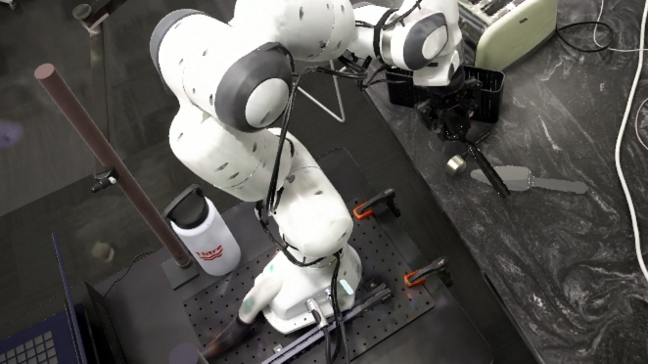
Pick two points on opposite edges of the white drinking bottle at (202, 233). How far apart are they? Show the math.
Physical size ≈ 8.9 cm
Edges: (186, 246), (222, 218)
Size in the image = √((222 - 186)² + (246 - 218)²) = 46 px
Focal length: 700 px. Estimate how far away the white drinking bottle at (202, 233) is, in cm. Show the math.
Distance = focal length × physical size / size in the image = 700 × 8.9 / 46 = 135.4 cm
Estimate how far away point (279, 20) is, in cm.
88.6
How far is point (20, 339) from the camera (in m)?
1.382
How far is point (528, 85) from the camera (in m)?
1.601
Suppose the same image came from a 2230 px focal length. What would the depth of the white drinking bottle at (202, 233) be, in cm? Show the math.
Distance = focal length × physical size / size in the image = 2230 × 8.9 / 46 = 431.5 cm
